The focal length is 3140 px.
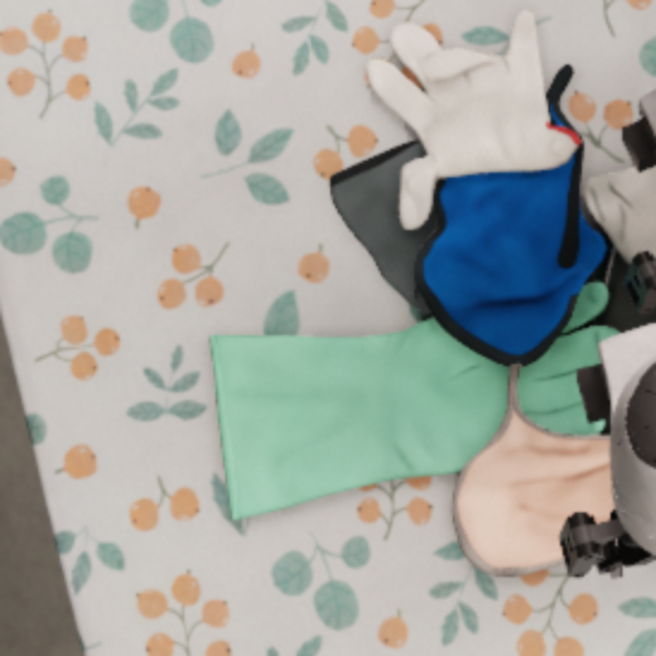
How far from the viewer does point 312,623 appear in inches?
84.72

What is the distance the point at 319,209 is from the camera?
2.227 metres

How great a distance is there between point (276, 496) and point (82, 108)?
32.3 centimetres

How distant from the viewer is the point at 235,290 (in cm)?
221.8

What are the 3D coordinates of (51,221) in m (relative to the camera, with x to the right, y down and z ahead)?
(-0.198, -0.076, 2.245)

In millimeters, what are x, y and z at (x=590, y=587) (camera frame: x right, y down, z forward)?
(179, 177, 2139)

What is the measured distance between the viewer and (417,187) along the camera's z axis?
7.249 feet

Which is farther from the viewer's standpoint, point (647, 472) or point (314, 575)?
point (314, 575)

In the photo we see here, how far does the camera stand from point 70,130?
2.261 metres

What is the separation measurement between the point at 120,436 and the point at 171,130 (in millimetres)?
227

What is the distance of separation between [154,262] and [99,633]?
268mm

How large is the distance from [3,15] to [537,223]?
0.422m

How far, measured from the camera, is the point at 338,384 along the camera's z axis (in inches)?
86.07

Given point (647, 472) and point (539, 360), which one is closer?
point (647, 472)

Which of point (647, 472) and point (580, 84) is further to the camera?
point (580, 84)

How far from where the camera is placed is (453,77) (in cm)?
223.5

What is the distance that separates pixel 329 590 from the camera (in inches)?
84.90
